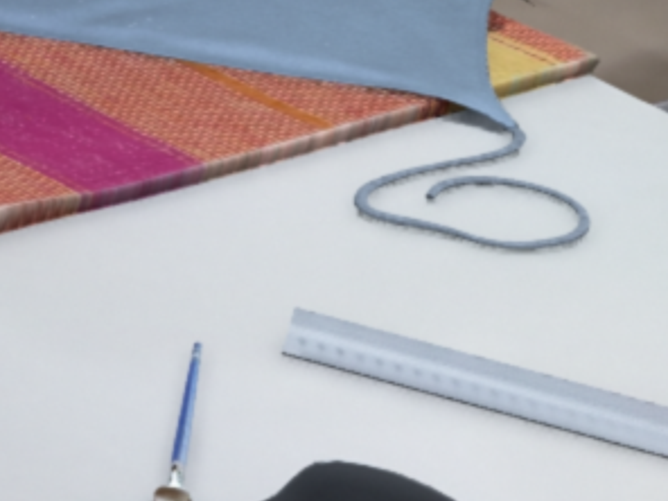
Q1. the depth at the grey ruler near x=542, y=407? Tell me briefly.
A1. 10.3 feet or so.

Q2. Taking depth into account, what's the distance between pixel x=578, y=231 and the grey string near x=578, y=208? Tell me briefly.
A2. Roughly 0.1 feet in a straight line.

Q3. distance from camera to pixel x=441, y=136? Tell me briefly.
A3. Depth: 11.4 feet.

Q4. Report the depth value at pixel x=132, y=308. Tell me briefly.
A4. About 10.6 feet.

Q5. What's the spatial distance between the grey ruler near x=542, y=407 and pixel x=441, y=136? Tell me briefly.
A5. roughly 1.2 feet

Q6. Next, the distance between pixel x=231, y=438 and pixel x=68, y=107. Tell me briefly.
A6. Around 1.3 feet.

